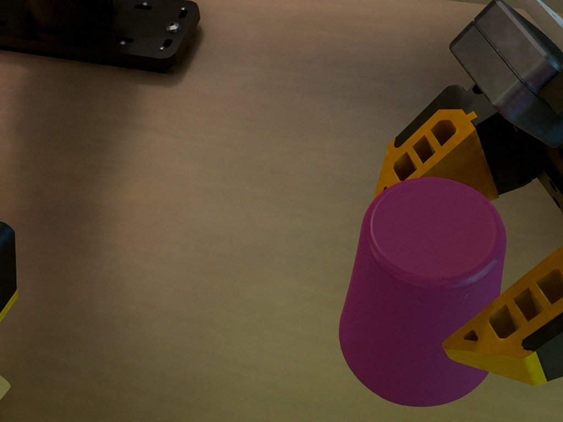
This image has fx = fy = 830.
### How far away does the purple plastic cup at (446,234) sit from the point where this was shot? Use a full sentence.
From the lens, the purple plastic cup at (446,234) is about 12.7 inches away.

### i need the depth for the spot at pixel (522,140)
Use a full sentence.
The estimated depth of the spot at pixel (522,140) from the camera is 14.3 inches.

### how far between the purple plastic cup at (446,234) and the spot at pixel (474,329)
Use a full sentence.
The distance of the purple plastic cup at (446,234) from the spot at pixel (474,329) is about 1.5 inches.

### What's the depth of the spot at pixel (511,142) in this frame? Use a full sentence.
Judging by eye, the spot at pixel (511,142) is 14.2 inches from the camera.

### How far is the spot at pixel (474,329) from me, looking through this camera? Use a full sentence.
Seen from the camera, the spot at pixel (474,329) lies at a depth of 12.5 inches.

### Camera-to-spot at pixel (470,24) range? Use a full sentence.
From where the picture was taken, the spot at pixel (470,24) is about 11.2 inches away.

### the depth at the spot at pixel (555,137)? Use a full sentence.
The depth of the spot at pixel (555,137) is 11.3 inches.

